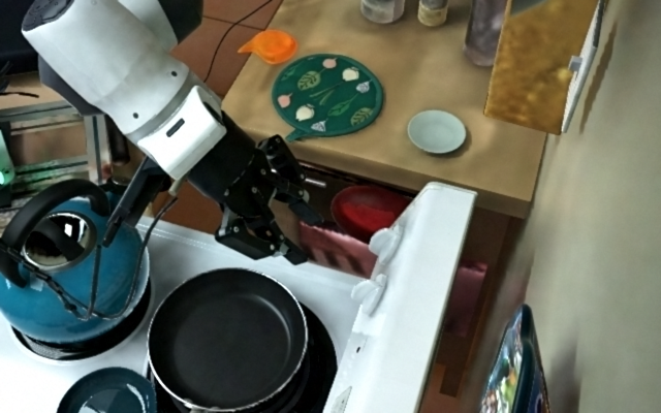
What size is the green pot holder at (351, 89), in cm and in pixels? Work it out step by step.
Real size ≈ 18.8 cm
Opposite edges: (272, 101), (382, 88)
Size in the image = √((382 − 272)² + (101 − 88)²) = 111 px
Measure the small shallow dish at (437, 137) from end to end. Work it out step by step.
Real size ≈ 9.4 cm
Opposite edges: (408, 131), (465, 131)
Size in the image = 465 − 408 = 57 px
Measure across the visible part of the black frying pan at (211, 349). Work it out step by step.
Real size ≈ 20.6 cm
Opposite edges: (155, 375), (299, 303)
Size in the image = √((299 − 155)² + (375 − 303)²) = 161 px
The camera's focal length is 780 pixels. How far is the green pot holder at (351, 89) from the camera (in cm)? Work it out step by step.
Distance = focal length × real size ÷ size in the image = 780 × 18.8 ÷ 111 = 132.1 cm
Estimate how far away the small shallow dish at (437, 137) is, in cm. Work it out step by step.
Distance = focal length × real size ÷ size in the image = 780 × 9.4 ÷ 57 = 128.6 cm
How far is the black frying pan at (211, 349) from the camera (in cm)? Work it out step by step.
Distance = focal length × real size ÷ size in the image = 780 × 20.6 ÷ 161 = 99.8 cm
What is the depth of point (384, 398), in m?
0.742
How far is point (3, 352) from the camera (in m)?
1.034
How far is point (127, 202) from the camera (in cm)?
75.6
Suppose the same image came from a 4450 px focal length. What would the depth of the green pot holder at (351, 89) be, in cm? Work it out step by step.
Distance = focal length × real size ÷ size in the image = 4450 × 18.8 ÷ 111 = 753.7 cm
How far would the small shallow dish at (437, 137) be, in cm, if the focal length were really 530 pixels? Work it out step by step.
Distance = focal length × real size ÷ size in the image = 530 × 9.4 ÷ 57 = 87.4 cm
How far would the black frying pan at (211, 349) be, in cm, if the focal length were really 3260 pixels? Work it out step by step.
Distance = focal length × real size ÷ size in the image = 3260 × 20.6 ÷ 161 = 417.1 cm
